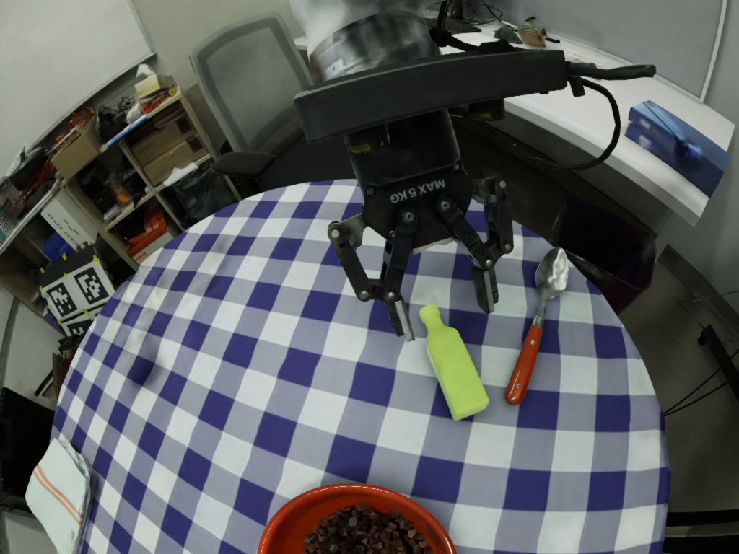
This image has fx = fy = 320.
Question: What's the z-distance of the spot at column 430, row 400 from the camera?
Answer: roughly 30.1 cm

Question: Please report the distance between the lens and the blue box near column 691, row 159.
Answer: roughly 35.8 cm

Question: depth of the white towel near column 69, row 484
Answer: roughly 25.8 cm

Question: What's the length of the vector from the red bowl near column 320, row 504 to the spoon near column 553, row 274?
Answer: roughly 34.7 cm

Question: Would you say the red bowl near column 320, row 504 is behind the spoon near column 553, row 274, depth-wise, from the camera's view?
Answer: no

